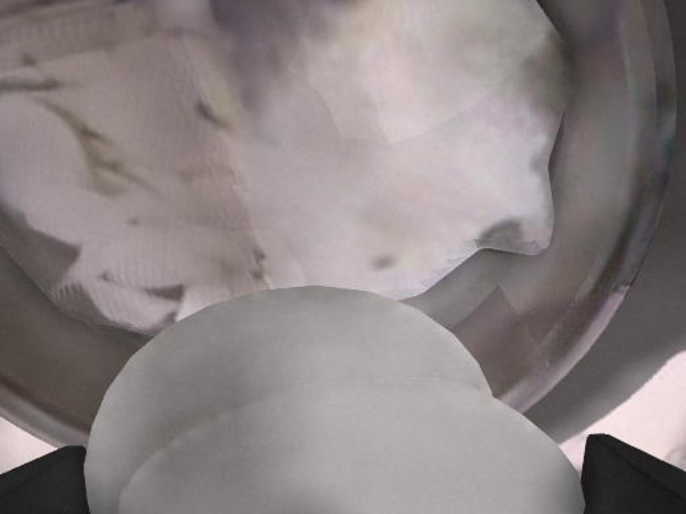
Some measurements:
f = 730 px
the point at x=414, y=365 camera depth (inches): 3.6
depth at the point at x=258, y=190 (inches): 12.8
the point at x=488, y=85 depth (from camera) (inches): 12.0
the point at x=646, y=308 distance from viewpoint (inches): 15.2
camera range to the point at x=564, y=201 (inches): 13.3
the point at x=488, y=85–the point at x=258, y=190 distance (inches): 4.3
